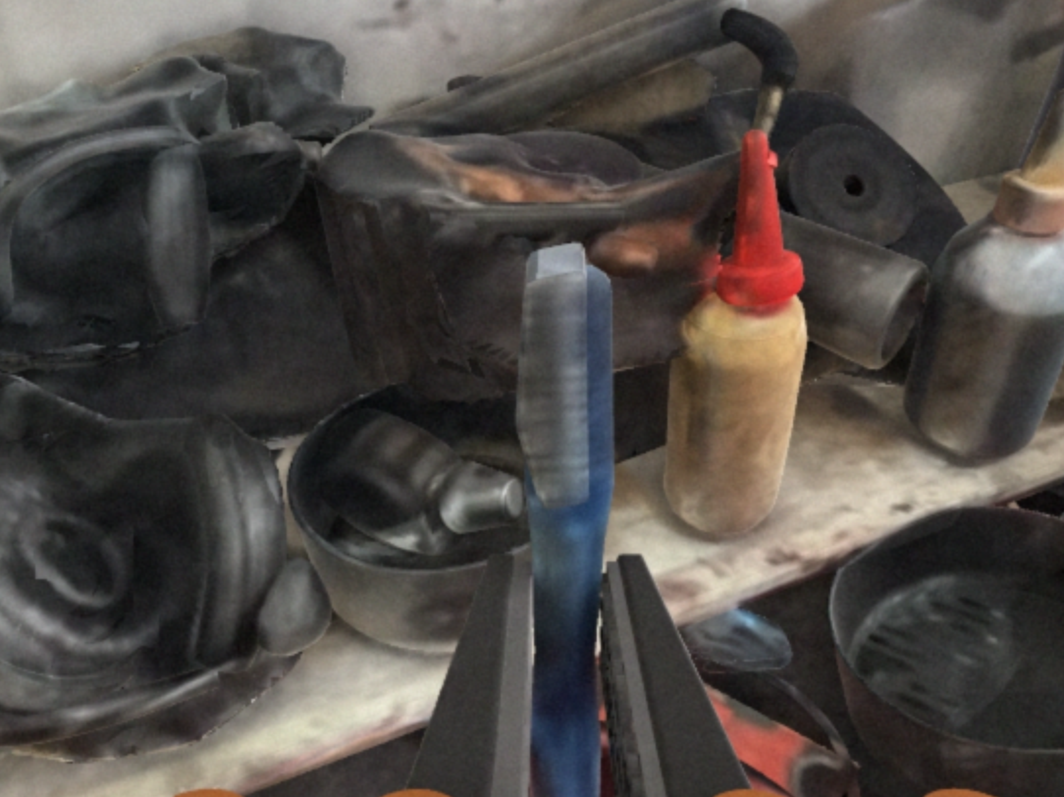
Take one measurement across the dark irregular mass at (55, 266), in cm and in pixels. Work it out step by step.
Real span ≈ 8.1 cm
Edge pixels: (4, 110), (88, 366)
Span in pixels = √((88 - 4)² + (366 - 110)²) = 269 px
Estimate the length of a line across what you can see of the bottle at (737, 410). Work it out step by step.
Real span ≈ 3.8 cm
Edge pixels: (669, 399), (792, 420)
Span in pixels = √((792 - 669)² + (420 - 399)²) = 125 px
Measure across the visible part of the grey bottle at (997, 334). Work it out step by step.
Real span ≈ 8.1 cm
Edge pixels: (968, 457), (1022, 232)
Span in pixels = √((1022 - 968)² + (457 - 232)²) = 231 px
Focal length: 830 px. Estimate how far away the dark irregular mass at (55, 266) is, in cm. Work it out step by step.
Distance = focal length · real span / span in pixels = 830 · 8.1 / 269 = 25.0 cm
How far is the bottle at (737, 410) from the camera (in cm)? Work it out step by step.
Distance = focal length · real span / span in pixels = 830 · 3.8 / 125 = 25.2 cm
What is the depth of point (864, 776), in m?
0.273
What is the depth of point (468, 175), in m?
0.259
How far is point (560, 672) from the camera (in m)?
0.143
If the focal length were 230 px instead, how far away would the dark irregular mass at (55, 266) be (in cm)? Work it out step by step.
Distance = focal length · real span / span in pixels = 230 · 8.1 / 269 = 6.9 cm
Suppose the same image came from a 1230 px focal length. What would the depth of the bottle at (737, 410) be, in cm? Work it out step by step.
Distance = focal length · real span / span in pixels = 1230 · 3.8 / 125 = 37.4 cm
